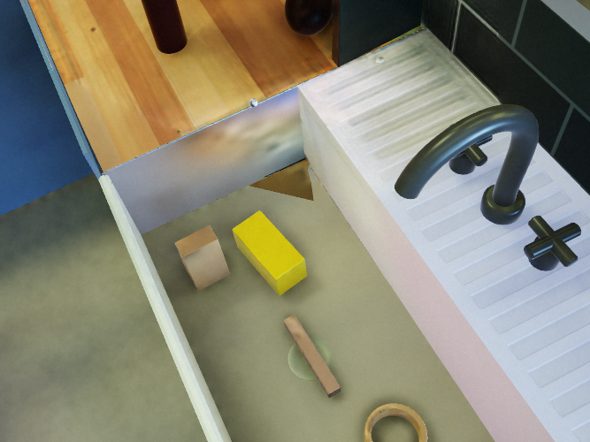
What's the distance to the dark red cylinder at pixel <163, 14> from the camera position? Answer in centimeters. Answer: 50.0 cm or so.
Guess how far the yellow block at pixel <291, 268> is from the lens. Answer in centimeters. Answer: Around 48.9 cm.
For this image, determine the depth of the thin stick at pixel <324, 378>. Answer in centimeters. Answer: 46.1 cm.
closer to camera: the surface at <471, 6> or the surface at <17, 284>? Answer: The nearer one is the surface at <471, 6>.
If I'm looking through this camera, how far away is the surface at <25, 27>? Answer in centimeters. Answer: About 86.3 cm from the camera.
